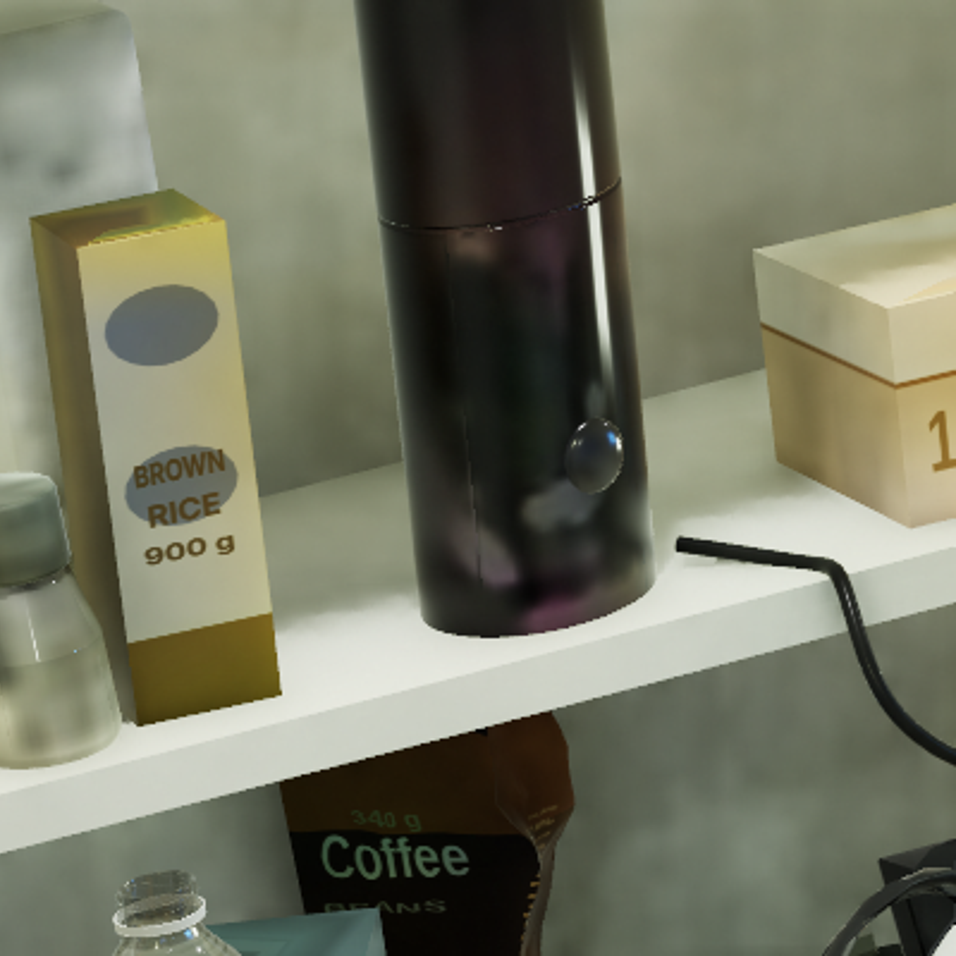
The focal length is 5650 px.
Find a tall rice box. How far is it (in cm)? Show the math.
Location: (166, 376)
Edge pixels: (124, 198), (191, 714)
Size in pixels = √((191 - 124)² + (714 - 198)²) = 520 px
True size ≈ 15.8 cm
Distance = focal length · true size / size in pixels = 5650 · 15.8 / 520 = 171.7 cm
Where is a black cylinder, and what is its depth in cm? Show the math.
Location: (481, 340)
Edge pixels: (387, 324), (633, 296)
Size in pixels = √((633 - 387)² + (324 - 296)²) = 248 px
True size ≈ 7.6 cm
Distance = focal length · true size / size in pixels = 5650 · 7.6 / 248 = 173.1 cm
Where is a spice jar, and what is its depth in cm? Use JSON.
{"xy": [10, 624], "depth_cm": 168.6}
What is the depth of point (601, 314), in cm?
173.2
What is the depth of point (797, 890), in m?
2.049
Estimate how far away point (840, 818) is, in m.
2.048
